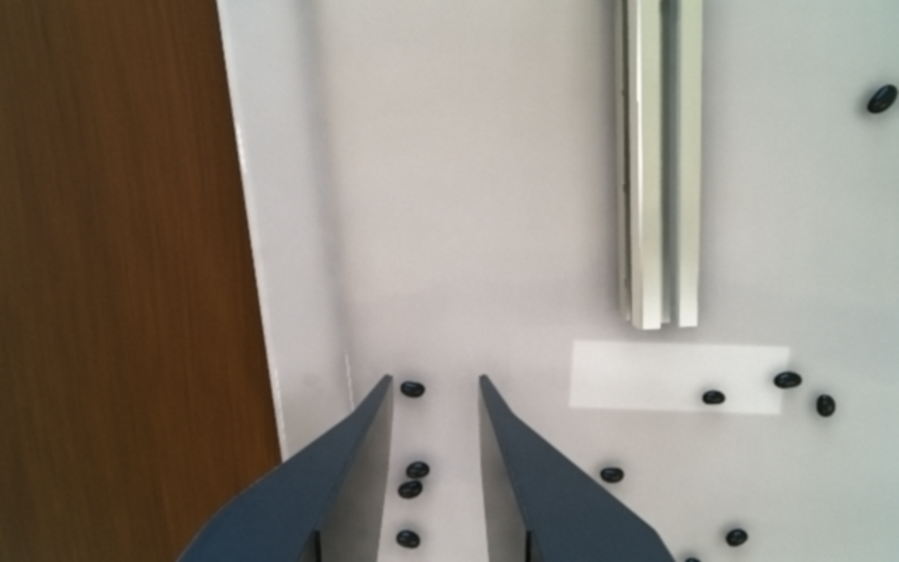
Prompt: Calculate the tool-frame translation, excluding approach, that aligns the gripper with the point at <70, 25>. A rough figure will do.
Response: It's 13cm left and 12cm up in the gripper's frame.

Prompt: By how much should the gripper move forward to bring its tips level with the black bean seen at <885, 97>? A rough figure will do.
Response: About 2cm.

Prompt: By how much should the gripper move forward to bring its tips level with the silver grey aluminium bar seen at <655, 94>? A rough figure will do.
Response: About 1cm.

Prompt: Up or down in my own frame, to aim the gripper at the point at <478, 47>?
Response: Shift up.

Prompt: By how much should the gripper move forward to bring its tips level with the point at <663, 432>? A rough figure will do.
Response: About 3cm.

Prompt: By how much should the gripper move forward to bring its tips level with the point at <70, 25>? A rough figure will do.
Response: About 4cm.

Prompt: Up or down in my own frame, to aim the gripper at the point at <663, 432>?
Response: Go down.

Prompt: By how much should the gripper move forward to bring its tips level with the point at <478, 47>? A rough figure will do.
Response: About 3cm.

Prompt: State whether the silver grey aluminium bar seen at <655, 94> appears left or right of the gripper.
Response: Right, no doubt.

